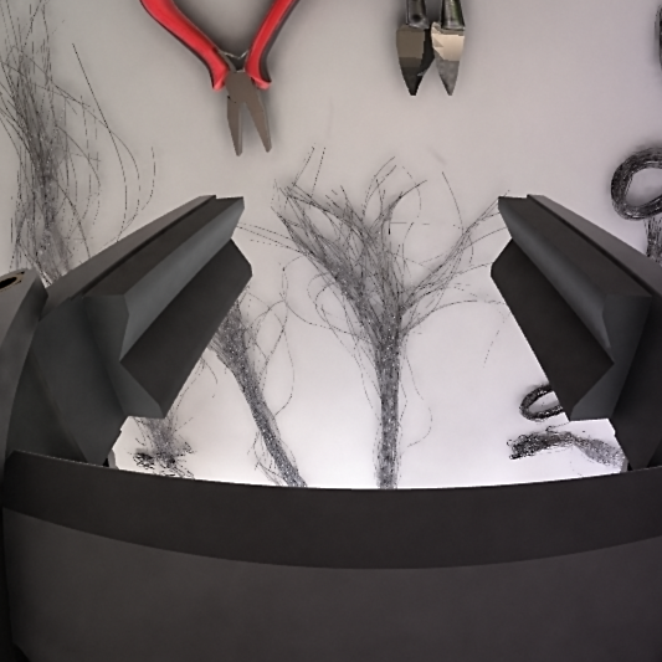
Seen from the camera, the point at 131,37 lies at a depth of 6.4 inches.
The red handled pliers seen at 193,36 and the dark thread snips seen at 427,49 are 4.2 inches apart.
Along the camera's viewing axis, the point at 604,226 is 8.3 inches out.
In this image, the depth of the point at 362,129 is roughly 7.6 inches.
Of the dark thread snips seen at 427,49 and the point at 538,294, the one farther from the camera is the dark thread snips seen at 427,49.
Looking through the camera, the point at 455,507 is about 0.8 inches away.
Looking at the red handled pliers seen at 193,36 and the point at 240,588, the one further back is the red handled pliers seen at 193,36.
The depth of the point at 503,152 is 7.5 inches.
